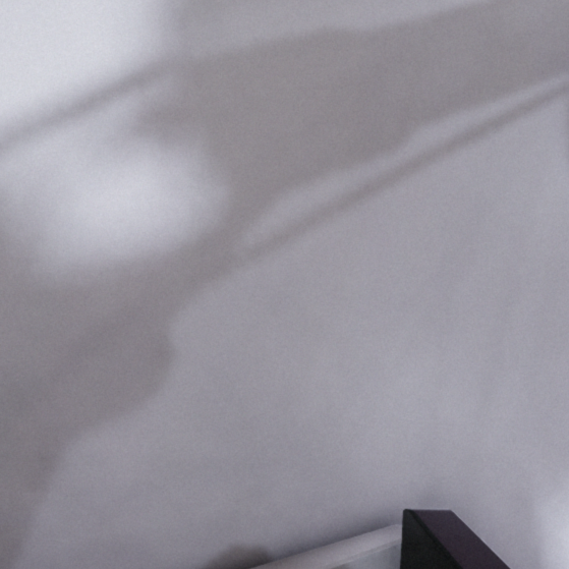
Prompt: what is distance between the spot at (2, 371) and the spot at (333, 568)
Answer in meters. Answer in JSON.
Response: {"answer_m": 0.074}

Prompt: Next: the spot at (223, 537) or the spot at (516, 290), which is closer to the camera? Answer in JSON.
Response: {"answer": "spot at (223, 537)"}

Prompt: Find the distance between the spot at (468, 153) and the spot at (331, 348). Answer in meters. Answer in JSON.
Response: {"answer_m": 0.072}

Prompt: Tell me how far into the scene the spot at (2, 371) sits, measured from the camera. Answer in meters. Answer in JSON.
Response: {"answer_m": 0.052}

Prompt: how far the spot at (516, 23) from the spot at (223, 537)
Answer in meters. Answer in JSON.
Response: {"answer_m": 0.172}

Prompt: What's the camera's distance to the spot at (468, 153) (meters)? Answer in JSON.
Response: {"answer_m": 0.109}

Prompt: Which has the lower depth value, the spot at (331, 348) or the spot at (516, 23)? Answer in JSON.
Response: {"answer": "spot at (331, 348)"}

